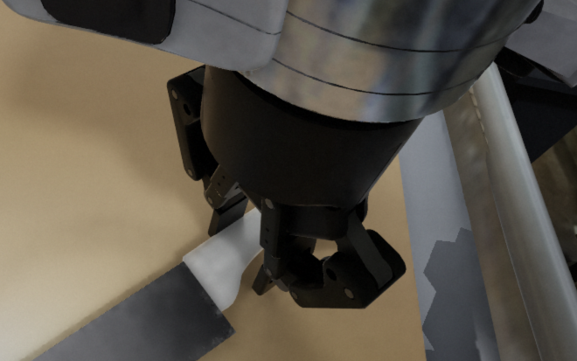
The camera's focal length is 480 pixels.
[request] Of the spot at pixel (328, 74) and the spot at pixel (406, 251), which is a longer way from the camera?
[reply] The spot at pixel (406, 251).
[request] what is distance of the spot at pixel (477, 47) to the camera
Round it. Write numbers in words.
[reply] Eleven centimetres.
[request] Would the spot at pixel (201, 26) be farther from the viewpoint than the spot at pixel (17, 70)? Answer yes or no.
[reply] No.
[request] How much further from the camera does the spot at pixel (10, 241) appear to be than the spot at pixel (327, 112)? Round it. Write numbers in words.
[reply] Fifteen centimetres.
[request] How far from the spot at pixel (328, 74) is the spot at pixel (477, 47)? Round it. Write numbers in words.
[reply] Three centimetres.
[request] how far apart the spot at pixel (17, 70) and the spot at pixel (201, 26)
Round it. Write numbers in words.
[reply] Twenty-nine centimetres.
